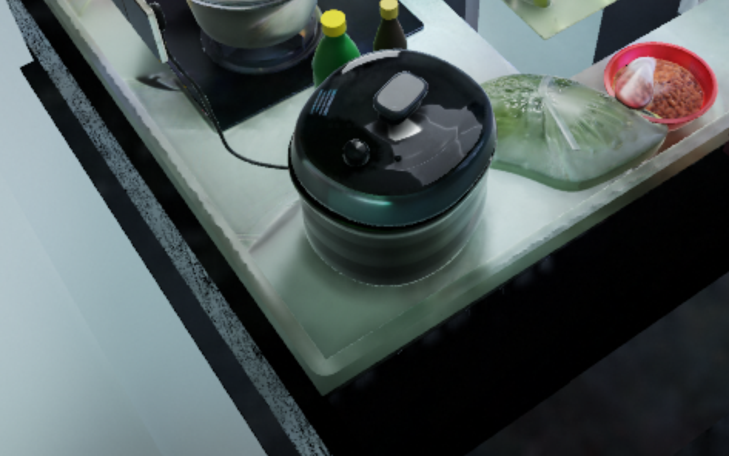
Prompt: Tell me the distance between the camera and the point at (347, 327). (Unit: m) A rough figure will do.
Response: 1.4

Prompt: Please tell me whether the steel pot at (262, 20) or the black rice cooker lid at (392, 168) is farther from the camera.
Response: steel pot

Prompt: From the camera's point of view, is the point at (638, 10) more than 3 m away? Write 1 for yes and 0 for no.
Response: 0

